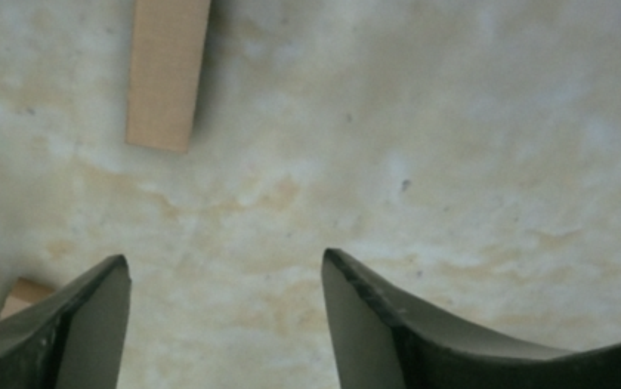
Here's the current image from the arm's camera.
Seen from the camera, the point at <114, 22> lies at a depth of 0.185 m.
Of the light wooden block near <164, 34> and the point at <317, 216>, the one farther from the camera is the point at <317, 216>.
From the lens, the point at <201, 382> is about 0.299 m away.
The camera's distance to the point at <581, 277> is greater than its distance to the point at <398, 71> by 0.074 m.
The camera is separated from the point at <555, 12> by 0.205 m.
